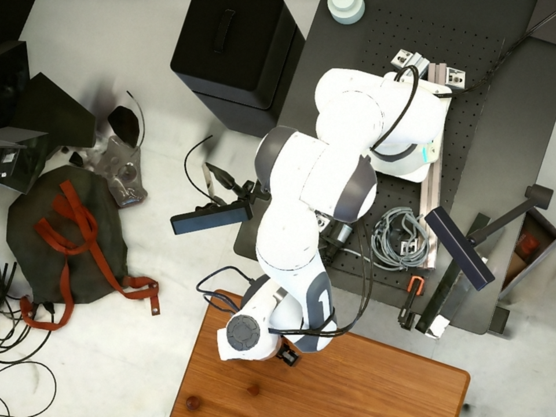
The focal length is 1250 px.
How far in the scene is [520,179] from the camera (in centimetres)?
273.1

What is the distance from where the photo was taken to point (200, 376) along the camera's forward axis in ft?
9.114

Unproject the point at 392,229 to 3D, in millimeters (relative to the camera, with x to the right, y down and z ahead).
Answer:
(250, 46, 2722)

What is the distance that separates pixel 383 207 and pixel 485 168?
0.240m

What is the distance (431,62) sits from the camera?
280.6 cm

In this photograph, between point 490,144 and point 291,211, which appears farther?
point 490,144

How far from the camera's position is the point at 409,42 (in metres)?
2.824

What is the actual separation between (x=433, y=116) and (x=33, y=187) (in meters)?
1.615

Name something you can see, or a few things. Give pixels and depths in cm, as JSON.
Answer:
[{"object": "rucksack", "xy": [48, 224], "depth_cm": 354.9}, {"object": "long flat black bar", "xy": [442, 297], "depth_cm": 270.4}]

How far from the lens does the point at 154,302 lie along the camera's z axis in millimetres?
3606

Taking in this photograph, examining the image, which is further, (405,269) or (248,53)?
(248,53)

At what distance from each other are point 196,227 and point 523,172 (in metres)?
0.735

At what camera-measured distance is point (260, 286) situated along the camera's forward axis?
95.49 inches

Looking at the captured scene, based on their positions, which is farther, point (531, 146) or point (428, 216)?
point (531, 146)

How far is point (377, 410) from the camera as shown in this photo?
269.0 cm

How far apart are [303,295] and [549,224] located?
1.249 m

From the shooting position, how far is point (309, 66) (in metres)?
2.873

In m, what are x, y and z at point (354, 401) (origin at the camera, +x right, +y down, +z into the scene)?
(0.166, 0.419, 2.703)
